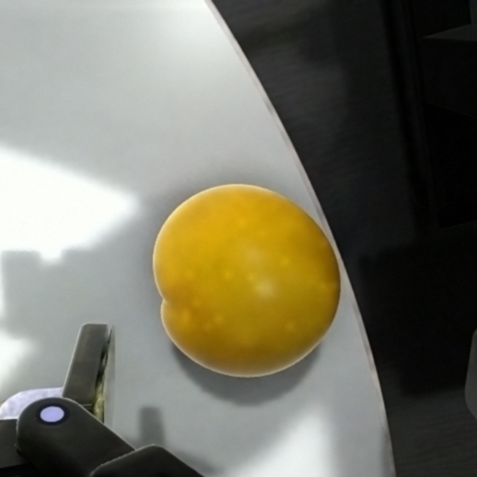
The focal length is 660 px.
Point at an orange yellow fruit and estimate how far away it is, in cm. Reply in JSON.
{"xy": [255, 305], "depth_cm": 18.8}
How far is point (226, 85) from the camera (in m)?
0.218
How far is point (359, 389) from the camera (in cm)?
25.6
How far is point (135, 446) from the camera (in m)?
0.267
